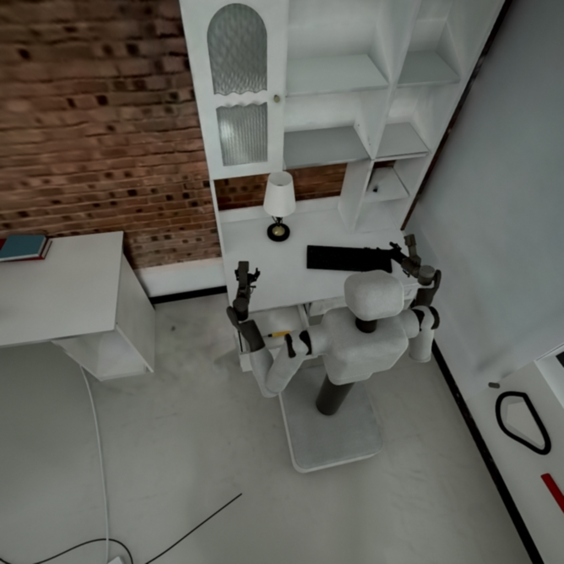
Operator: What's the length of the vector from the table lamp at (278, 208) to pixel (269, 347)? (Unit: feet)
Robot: 2.2ft.
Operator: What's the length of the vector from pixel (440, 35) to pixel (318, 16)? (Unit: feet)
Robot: 1.7ft.
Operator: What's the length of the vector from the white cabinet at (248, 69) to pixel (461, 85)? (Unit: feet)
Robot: 2.7ft.
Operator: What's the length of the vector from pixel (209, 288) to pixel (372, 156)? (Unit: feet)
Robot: 4.9ft.
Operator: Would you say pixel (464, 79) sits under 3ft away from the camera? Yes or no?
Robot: No.
